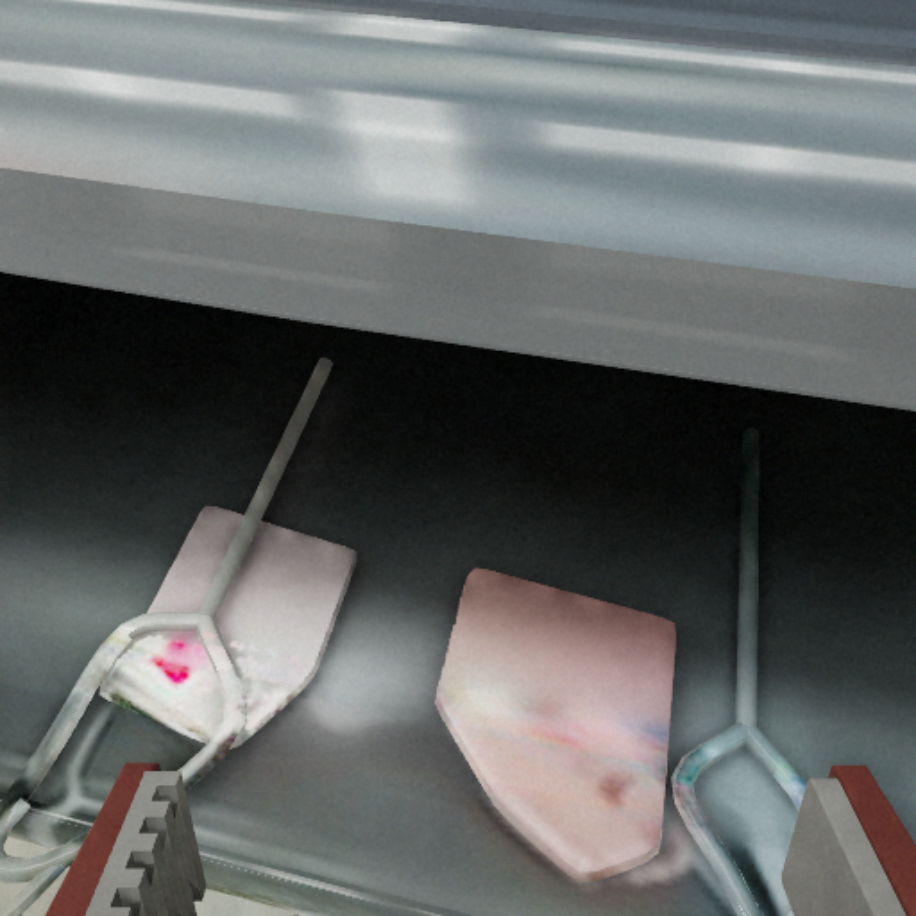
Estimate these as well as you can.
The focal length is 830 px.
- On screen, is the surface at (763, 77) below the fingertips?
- No.
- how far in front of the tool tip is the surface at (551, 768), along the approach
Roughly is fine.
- Roughly 0.27 meters ahead of the tips.
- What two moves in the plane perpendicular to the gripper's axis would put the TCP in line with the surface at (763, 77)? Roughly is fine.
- Go 0.04 meters right and 0.08 meters up.
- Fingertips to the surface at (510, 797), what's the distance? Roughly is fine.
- About 0.40 meters.
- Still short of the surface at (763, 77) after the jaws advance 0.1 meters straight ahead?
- No.
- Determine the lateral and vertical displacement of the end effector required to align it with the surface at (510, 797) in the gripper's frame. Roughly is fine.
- You'd move 0.03 meters right and 0.31 meters down.
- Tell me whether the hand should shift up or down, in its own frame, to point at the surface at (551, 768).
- It's down in the gripper's frame.
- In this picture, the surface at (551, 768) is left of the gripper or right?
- Right, that's it.
